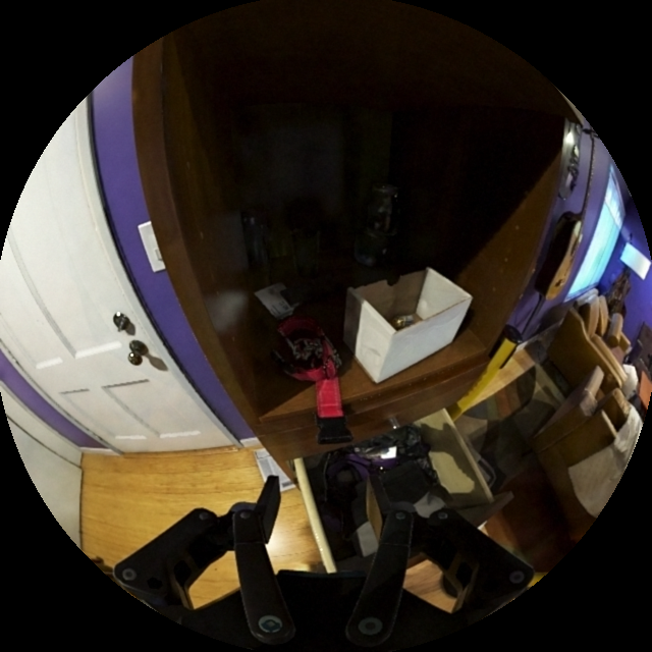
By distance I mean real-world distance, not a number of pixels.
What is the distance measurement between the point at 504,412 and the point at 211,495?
6.657 feet

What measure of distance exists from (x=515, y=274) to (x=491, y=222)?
0.260 ft

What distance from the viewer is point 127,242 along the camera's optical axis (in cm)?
36.4

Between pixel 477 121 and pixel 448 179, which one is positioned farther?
pixel 448 179

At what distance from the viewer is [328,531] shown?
33.5cm

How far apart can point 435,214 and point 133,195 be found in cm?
60.7

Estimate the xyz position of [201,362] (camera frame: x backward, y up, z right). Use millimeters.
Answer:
(-671, -119, -411)

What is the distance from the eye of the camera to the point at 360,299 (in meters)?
0.238

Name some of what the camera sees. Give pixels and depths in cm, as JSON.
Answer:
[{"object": "pink collar", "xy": [333, 413], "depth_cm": 22.3}, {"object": "dark rounded container", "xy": [368, 253], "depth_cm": 45.0}, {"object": "white open box", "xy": [426, 304], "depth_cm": 32.2}]

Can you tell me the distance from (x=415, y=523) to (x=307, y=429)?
17.9 cm

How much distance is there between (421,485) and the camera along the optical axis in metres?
0.350

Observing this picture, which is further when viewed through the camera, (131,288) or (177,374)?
(177,374)

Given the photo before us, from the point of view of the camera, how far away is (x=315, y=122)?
323 mm

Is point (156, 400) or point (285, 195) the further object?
point (156, 400)

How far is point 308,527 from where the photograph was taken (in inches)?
33.41

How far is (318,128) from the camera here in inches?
13.12

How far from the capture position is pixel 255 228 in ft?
1.366

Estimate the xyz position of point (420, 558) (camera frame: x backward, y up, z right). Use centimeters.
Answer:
(-18.0, -32.6, 13.2)
